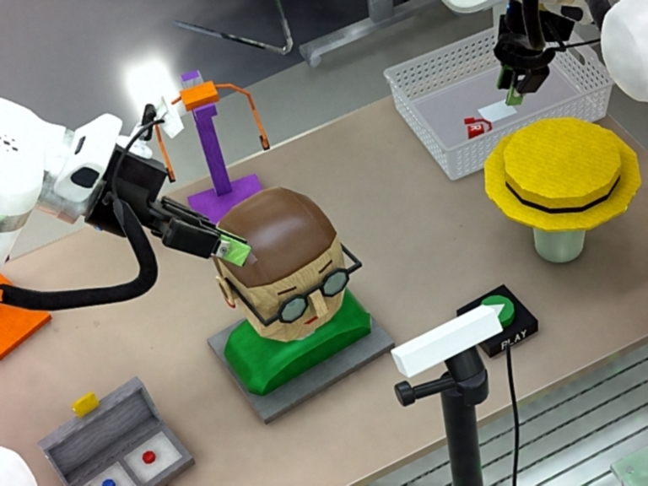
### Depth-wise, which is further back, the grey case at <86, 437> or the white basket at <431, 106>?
the white basket

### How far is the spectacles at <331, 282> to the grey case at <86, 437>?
1.2 ft

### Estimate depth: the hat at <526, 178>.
4.8 ft

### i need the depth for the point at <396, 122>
5.9 ft

